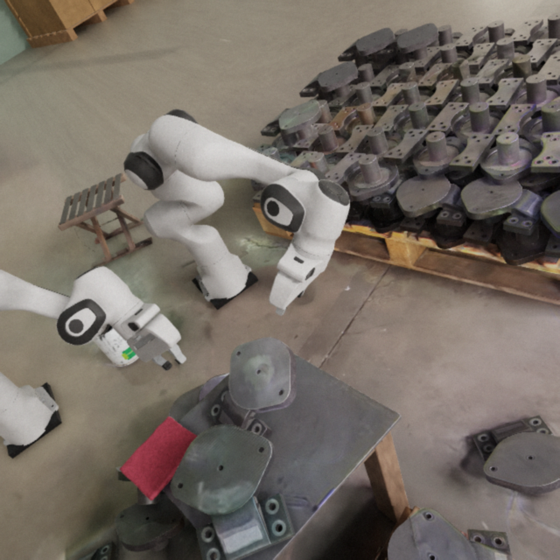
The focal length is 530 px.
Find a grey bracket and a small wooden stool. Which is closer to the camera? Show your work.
Grey bracket: at (241, 468), depth ≈ 83.2 cm
Small wooden stool: at (87, 199), depth ≈ 226.1 cm
Compare the depths: 83.2 < 226.1
Answer: grey bracket
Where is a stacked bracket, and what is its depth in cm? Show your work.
Location: (441, 149)
Endpoints: (413, 159), (492, 143)
Size in the image = √((492 - 413)² + (159 - 143)²) = 81 px
Real size ≈ 20.5 cm
Depth = focal length · real size / size in the image = 530 · 20.5 / 81 = 134.1 cm
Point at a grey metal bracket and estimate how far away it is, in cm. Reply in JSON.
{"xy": [259, 361], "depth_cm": 96.9}
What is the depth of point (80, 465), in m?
1.483
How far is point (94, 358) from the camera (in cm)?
181.1
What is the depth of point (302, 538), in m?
1.117
